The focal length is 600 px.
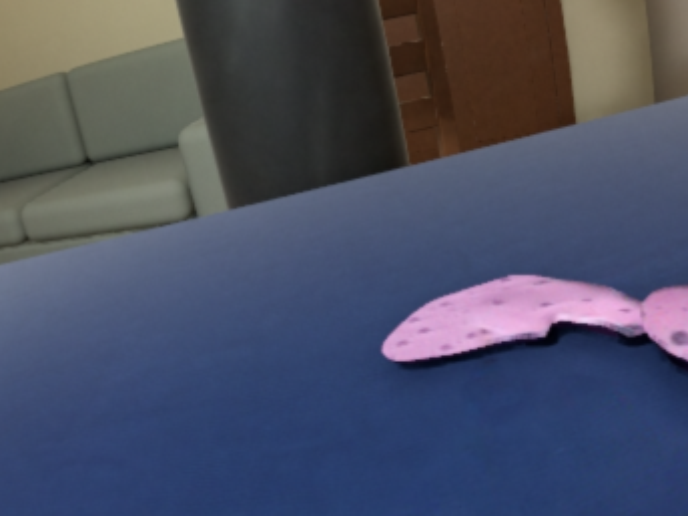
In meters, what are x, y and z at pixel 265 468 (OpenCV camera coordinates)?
(-0.015, 0.043, 0.117)

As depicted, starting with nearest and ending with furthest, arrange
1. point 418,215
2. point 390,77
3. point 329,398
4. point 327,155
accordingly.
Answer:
1. point 329,398
2. point 418,215
3. point 327,155
4. point 390,77

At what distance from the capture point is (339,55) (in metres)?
0.33

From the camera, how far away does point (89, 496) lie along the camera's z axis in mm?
114

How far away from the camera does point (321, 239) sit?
229 mm

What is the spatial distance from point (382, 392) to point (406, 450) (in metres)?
0.02

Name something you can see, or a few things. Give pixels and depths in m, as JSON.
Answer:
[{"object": "pink scrap", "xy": [504, 314], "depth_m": 0.144}]

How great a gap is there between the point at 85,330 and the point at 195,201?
171.9cm

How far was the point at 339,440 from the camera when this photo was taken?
4.78 inches

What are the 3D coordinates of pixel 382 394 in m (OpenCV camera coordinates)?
(0.009, 0.031, 0.133)

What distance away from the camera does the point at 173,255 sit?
0.24 meters

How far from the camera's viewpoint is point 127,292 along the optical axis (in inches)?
8.50

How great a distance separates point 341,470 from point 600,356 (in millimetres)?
62

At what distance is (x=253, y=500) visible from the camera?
0.11 m

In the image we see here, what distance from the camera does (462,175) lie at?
26.6cm

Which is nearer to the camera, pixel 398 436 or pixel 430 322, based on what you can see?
pixel 398 436

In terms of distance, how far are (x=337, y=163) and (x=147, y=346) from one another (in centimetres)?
19.9

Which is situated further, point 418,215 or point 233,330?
point 418,215
